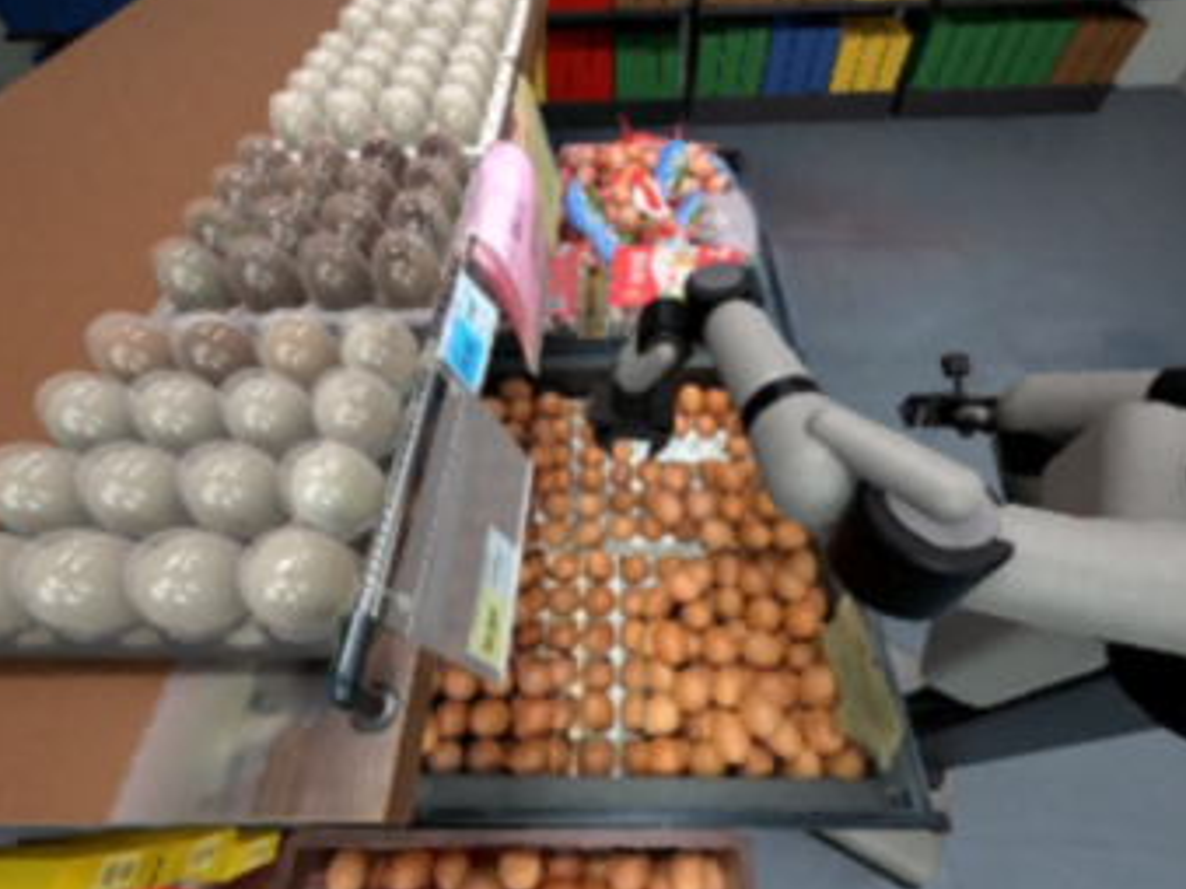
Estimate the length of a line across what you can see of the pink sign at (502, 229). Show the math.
Real span ≈ 15.6 cm
Edges: (492, 144), (516, 331)
Apparent span = √((516 − 492)² + (331 − 144)²) = 189 px
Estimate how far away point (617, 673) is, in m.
0.67
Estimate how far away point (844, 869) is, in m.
1.18
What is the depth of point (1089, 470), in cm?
47.9
